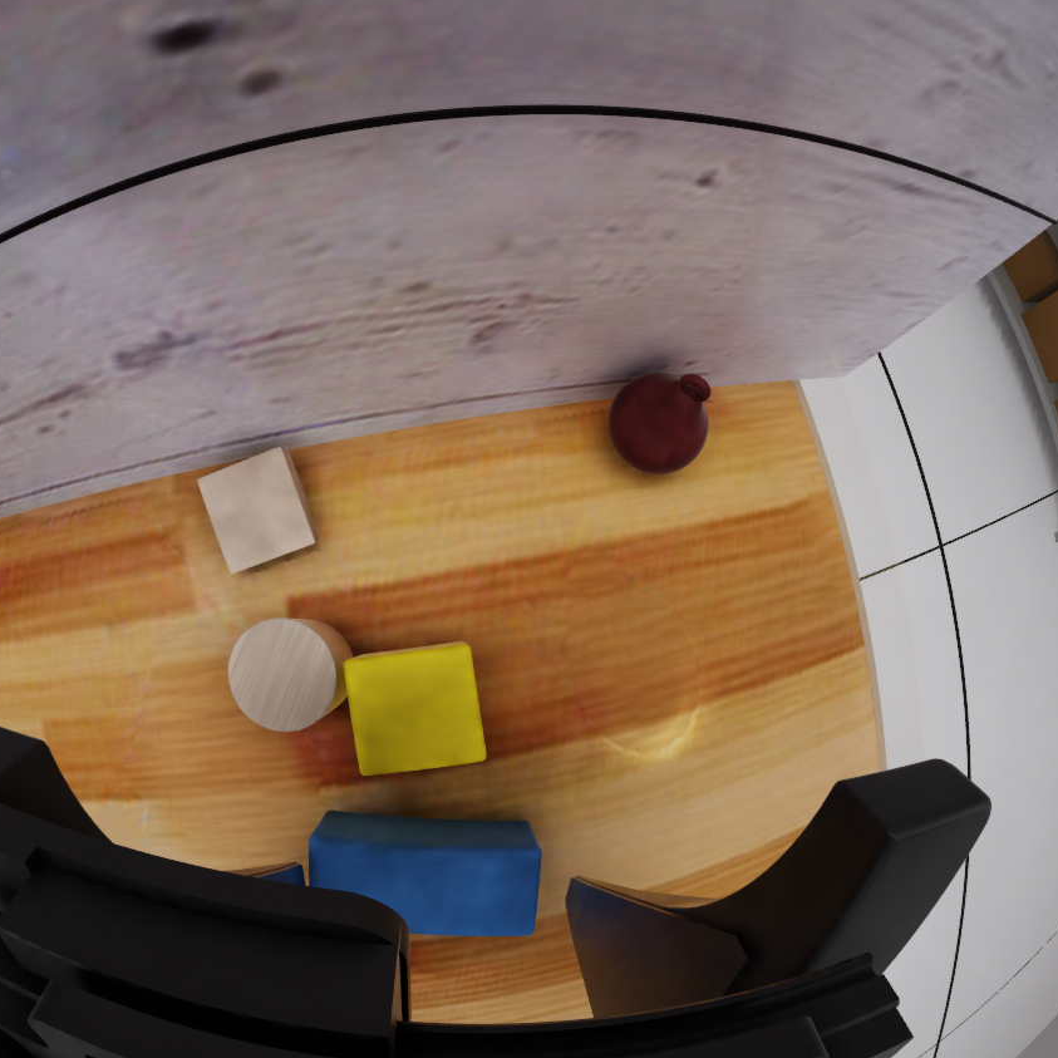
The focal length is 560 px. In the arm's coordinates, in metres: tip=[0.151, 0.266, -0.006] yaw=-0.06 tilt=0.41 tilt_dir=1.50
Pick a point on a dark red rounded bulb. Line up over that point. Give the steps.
Dark red rounded bulb: at (643, 427)
Going straight down, the gripper lands at: (437, 854)
Gap right in the picture ~ 0.054 m
Gap up in the picture ~ 0.132 m
Picture right, in the arm's axes = (cos(yaw), sin(yaw)) = (cos(-0.06), sin(-0.06)) = (0.998, -0.060)
Picture up, in the arm's axes = (-sin(yaw), cos(yaw)) = (0.060, 0.998)
Move = gap right * picture right + gap up * picture up = 0.054 * (0.998, -0.060) + 0.132 * (0.060, 0.998) = (0.062, 0.128) m
Goal = tip + move = (0.151, 0.266) + (0.062, 0.128) = (0.213, 0.394) m
Distance to move = sqrt(0.062**2 + 0.128**2) = 0.142 m
Lined up already (within 0.02 m)? 0.142 >= 0.02, so no
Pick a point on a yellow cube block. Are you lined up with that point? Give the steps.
Yellow cube block: at (394, 699)
Going straight down, the gripper lands at: (437, 854)
Gap right in the picture ~ -0.012 m
Gap up in the picture ~ 0.055 m
Picture right, in the arm's axes = (cos(yaw), sin(yaw)) = (cos(-0.06), sin(-0.06)) = (0.998, -0.060)
Picture up, in the arm's axes = (-sin(yaw), cos(yaw)) = (0.060, 0.998)
Move = gap right * picture right + gap up * picture up = -0.012 * (0.998, -0.060) + 0.055 * (0.060, 0.998) = (-0.009, 0.056) m
Goal = tip + move = (0.151, 0.266) + (-0.009, 0.056) = (0.142, 0.322) m
Distance to move = sqrt((-0.009)**2 + 0.056**2) = 0.057 m
Lined up (within 0.02 m)? 0.057 >= 0.02, so no
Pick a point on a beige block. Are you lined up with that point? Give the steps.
Beige block: at (257, 532)
Going straight down, the gripper lands at: (437, 854)
Gap right in the picture ~ -0.058 m
Gap up in the picture ~ 0.099 m
Picture right, in the arm's axes = (cos(yaw), sin(yaw)) = (cos(-0.06), sin(-0.06)) = (0.998, -0.060)
Picture up, in the arm's axes = (-sin(yaw), cos(yaw)) = (0.060, 0.998)
Move = gap right * picture right + gap up * picture up = -0.058 * (0.998, -0.060) + 0.099 * (0.060, 0.998) = (-0.052, 0.102) m
Goal = tip + move = (0.151, 0.266) + (-0.052, 0.102) = (0.099, 0.368) m
Distance to move = sqrt((-0.052)**2 + 0.102**2) = 0.114 m
Lined up (within 0.02 m)? 0.114 >= 0.02, so no
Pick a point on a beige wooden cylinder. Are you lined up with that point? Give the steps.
Beige wooden cylinder: at (286, 660)
Going straight down, the gripper lands at: (437, 854)
Gap right in the picture ~ -0.042 m
Gap up in the picture ~ 0.063 m
Picture right, in the arm's axes = (cos(yaw), sin(yaw)) = (cos(-0.06), sin(-0.06)) = (0.998, -0.060)
Picture up, in the arm's axes = (-sin(yaw), cos(yaw)) = (0.060, 0.998)
Move = gap right * picture right + gap up * picture up = -0.042 * (0.998, -0.060) + 0.063 * (0.060, 0.998) = (-0.038, 0.065) m
Goal = tip + move = (0.151, 0.266) + (-0.038, 0.065) = (0.113, 0.331) m
Distance to move = sqrt((-0.038)**2 + 0.065**2) = 0.075 m
Lined up (within 0.02 m)? 0.075 >= 0.02, so no
